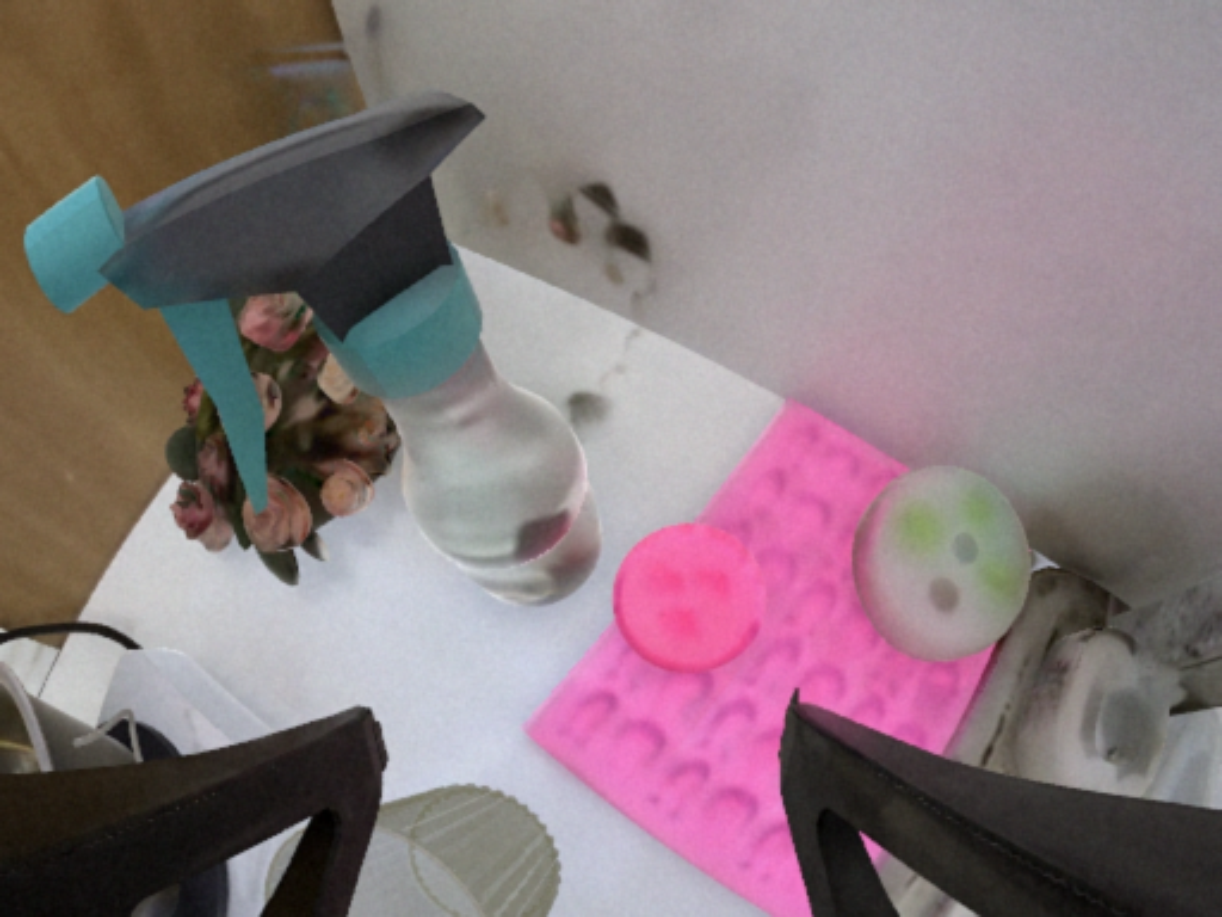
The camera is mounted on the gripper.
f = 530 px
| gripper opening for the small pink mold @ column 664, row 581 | 5.4 cm |
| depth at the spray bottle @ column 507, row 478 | 12.6 cm |
